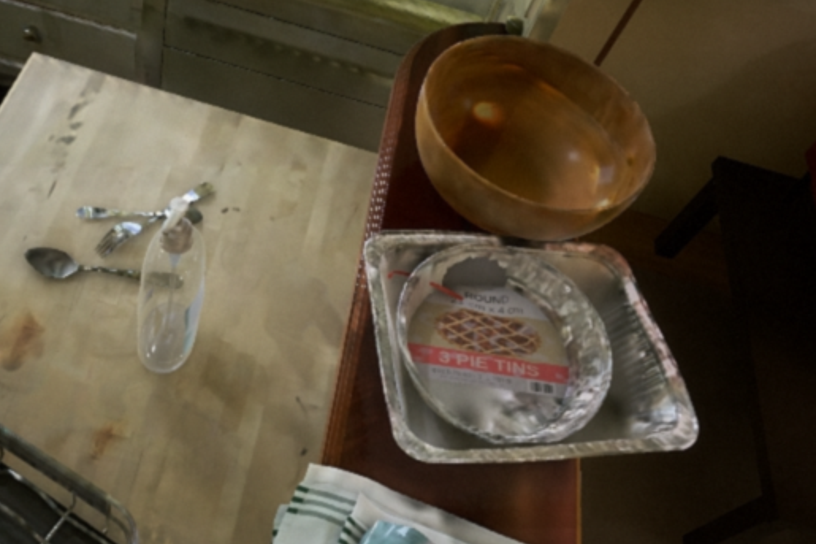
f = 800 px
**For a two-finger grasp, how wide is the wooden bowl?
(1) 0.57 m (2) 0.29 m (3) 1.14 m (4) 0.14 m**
2

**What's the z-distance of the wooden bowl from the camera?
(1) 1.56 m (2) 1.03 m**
2

